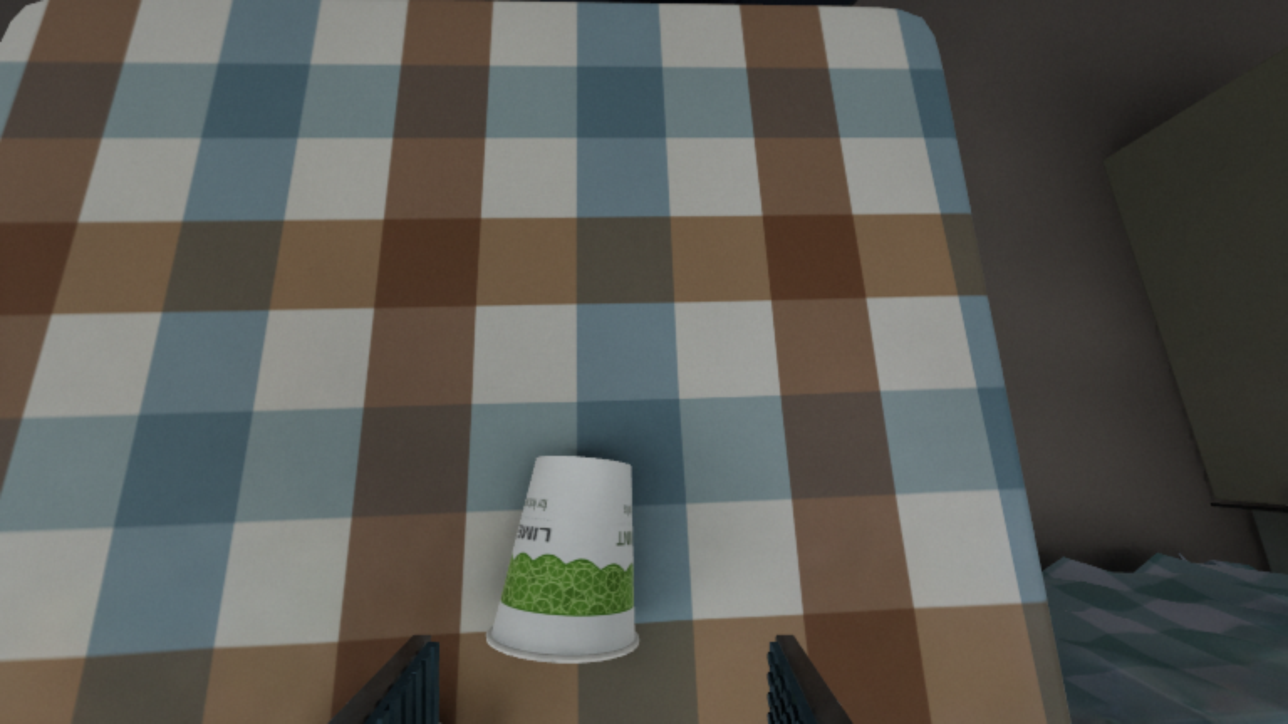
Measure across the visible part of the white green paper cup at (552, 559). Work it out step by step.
True span ≈ 5.8 cm
Edge pixels: (509, 559), (633, 559)
Span in pixels = 633 - 509 = 124 px
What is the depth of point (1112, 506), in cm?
69.7
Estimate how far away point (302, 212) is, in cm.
27.8
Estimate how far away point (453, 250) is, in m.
0.28
